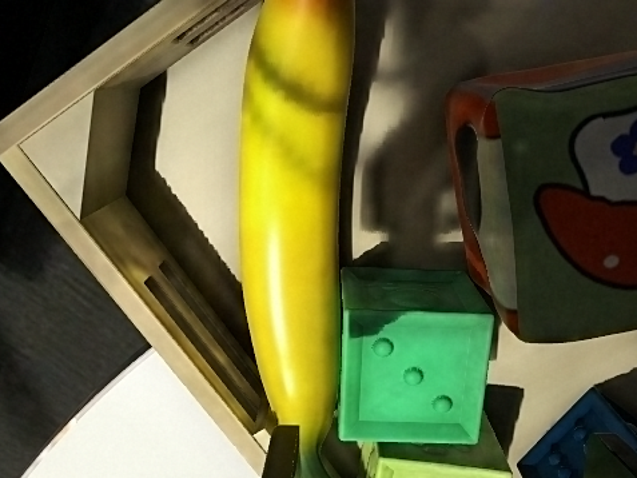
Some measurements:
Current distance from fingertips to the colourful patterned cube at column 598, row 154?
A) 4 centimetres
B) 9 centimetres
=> B
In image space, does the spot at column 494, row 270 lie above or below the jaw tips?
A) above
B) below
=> A
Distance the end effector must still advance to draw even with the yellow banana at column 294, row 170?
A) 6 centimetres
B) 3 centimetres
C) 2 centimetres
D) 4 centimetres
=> A
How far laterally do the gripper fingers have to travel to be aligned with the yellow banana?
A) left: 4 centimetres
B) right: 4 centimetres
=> A
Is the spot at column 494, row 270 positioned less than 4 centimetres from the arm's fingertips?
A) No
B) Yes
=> A
